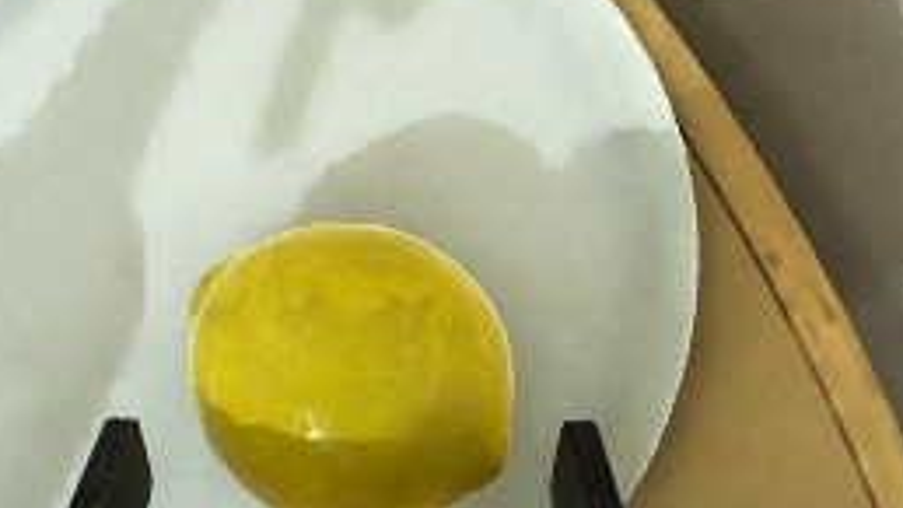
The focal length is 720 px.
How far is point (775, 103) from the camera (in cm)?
31.5
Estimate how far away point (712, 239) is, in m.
0.197
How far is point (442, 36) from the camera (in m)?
0.212
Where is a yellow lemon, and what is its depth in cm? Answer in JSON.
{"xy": [348, 436], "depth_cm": 12.2}
